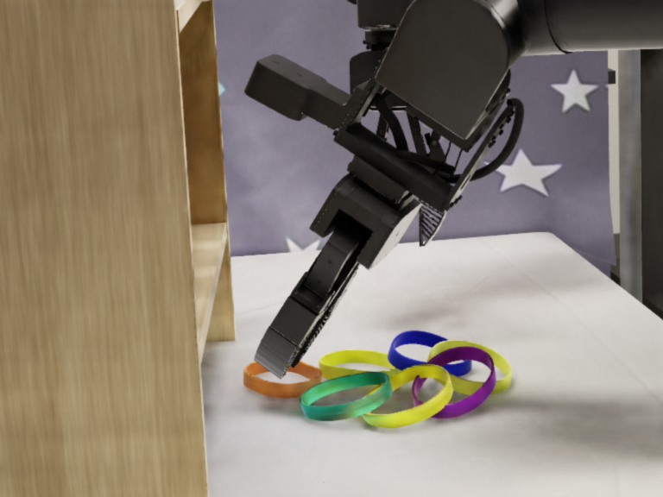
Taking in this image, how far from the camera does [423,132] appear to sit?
1810mm

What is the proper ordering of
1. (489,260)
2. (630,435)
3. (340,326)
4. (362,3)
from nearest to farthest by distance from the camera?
(630,435), (362,3), (340,326), (489,260)

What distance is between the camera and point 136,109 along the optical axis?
1.056 meters

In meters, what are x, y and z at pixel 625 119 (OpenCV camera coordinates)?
(0.320, -0.141, 1.869)

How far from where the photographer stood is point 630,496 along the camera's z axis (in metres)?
1.109

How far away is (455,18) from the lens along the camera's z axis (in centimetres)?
111.6

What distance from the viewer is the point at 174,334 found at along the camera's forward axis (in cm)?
109.1

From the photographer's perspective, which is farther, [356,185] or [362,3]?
[362,3]

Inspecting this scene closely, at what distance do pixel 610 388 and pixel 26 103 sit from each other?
0.521 m

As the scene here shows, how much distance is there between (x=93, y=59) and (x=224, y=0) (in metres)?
0.719

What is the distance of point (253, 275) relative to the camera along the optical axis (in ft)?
5.632

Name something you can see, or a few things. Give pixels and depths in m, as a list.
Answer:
- yellow wristband [383,420]: 1.249 m
- green wristband [337,386]: 1.313 m
- purple wristband [447,355]: 1.321 m
- blue wristband [397,357]: 1.355 m

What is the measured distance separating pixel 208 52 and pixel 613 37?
43.0 centimetres

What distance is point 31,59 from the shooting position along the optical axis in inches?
41.27

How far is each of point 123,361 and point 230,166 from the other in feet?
2.343

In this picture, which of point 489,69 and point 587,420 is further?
point 587,420

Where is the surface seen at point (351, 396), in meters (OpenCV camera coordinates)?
(0.016, 0.115, 1.333)

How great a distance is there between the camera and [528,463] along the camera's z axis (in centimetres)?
117.4
